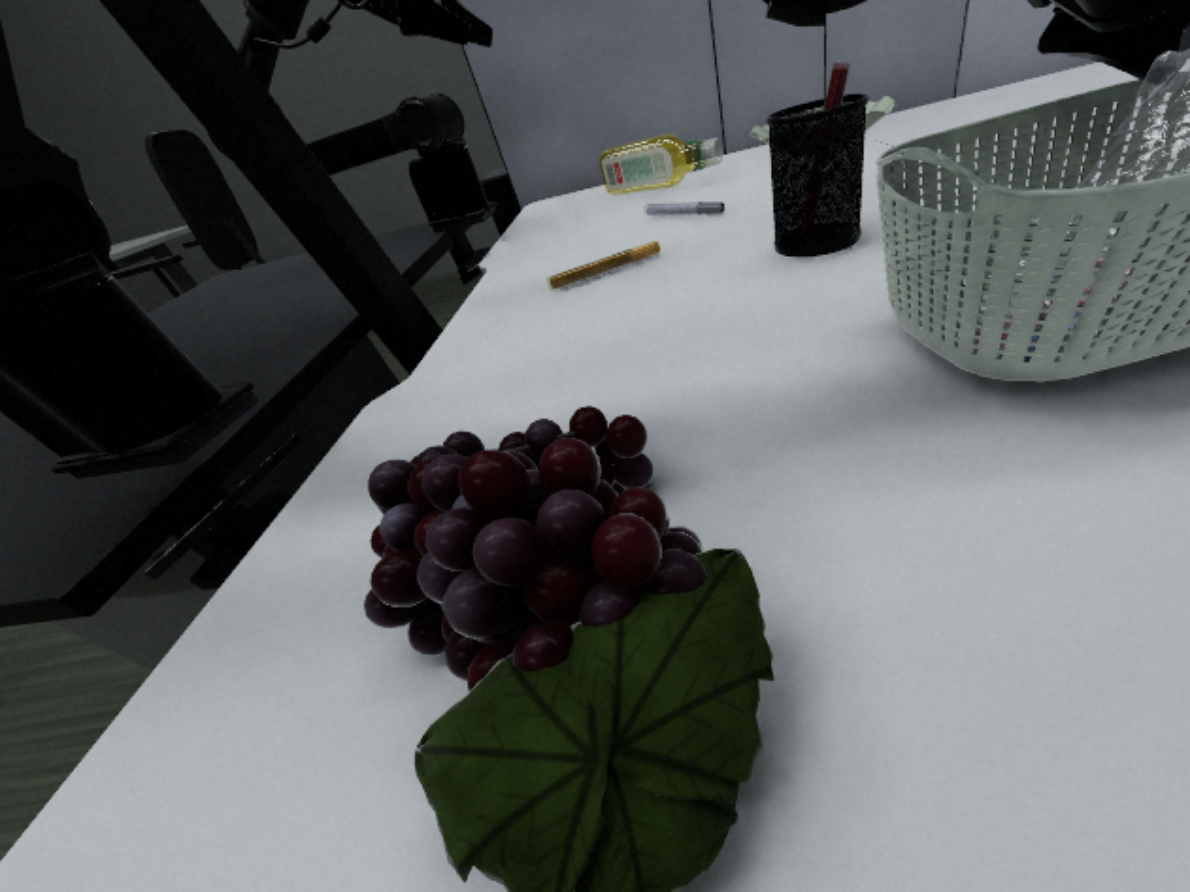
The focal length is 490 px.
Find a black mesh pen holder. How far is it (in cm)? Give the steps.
Position in the image: (828, 138)
Edges: (817, 99), (817, 256)
Size in pixels = 256 - 99 = 157 px
True size ≈ 13.8 cm
Depth = focal length · true size / size in pixels = 490 · 13.8 / 157 = 43.1 cm
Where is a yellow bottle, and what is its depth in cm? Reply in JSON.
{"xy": [632, 165], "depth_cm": 81.4}
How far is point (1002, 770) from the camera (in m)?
0.14
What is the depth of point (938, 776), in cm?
13.8
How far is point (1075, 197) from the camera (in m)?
0.18
